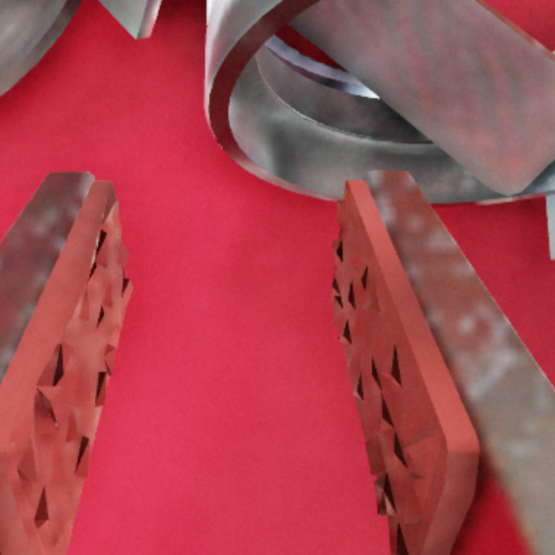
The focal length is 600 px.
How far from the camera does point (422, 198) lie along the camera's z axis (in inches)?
2.50

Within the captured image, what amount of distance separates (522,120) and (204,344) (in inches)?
2.44

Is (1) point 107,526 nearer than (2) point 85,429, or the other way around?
(2) point 85,429

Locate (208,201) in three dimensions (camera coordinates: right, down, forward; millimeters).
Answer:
(-12, -13, 104)

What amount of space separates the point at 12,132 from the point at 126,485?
6.1cm

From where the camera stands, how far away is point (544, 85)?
0.301 ft

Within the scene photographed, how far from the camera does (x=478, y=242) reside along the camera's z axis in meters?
0.117

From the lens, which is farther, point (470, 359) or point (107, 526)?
point (107, 526)

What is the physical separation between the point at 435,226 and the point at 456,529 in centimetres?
2.9

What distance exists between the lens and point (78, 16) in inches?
4.08

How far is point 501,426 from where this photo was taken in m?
0.037

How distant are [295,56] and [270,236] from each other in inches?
1.22

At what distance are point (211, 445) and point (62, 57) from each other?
0.071m

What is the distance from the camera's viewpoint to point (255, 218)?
10.6 centimetres

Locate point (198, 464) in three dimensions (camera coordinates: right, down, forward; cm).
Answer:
(-1.3, 3.1, 9.7)

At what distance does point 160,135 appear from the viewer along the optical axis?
0.104 metres

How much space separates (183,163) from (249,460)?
52mm

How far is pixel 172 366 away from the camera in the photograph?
98 mm

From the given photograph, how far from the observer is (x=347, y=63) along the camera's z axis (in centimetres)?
10.7

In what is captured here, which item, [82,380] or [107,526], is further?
[107,526]

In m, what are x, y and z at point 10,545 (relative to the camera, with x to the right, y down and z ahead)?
(-0.018, 0.018, 0.038)
